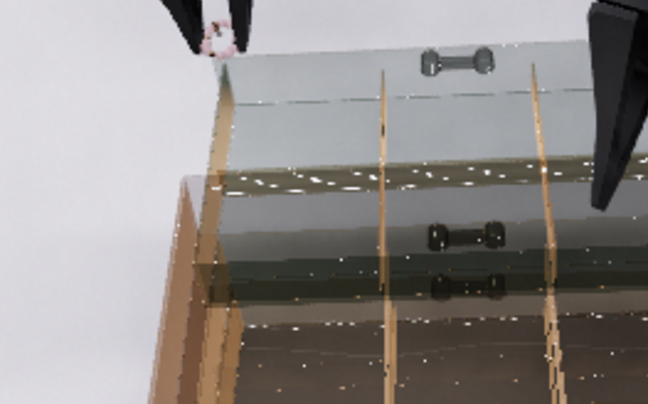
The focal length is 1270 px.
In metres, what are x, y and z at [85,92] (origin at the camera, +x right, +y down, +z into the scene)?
(-0.139, -0.064, 0.750)

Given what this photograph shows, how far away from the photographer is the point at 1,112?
0.74 m

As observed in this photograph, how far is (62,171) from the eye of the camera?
2.310 ft

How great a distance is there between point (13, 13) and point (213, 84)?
15.6 cm

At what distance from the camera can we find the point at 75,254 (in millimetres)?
658

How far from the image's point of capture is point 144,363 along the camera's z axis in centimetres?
60.4

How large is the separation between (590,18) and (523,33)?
0.28 metres

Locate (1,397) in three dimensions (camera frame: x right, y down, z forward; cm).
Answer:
(-14.8, 9.0, 59.9)

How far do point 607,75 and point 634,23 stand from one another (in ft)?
0.07

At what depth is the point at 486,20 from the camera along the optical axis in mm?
761

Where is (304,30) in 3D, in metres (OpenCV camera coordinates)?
(-0.012, -0.104, 0.772)

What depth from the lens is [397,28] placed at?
0.76m

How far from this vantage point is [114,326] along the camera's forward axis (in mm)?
622

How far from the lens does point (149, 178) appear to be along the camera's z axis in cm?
69.3

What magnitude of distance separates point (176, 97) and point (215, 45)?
1.96 inches

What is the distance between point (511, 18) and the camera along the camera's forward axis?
0.76 meters

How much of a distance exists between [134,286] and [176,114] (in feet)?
0.42

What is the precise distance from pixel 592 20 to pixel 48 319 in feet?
1.02
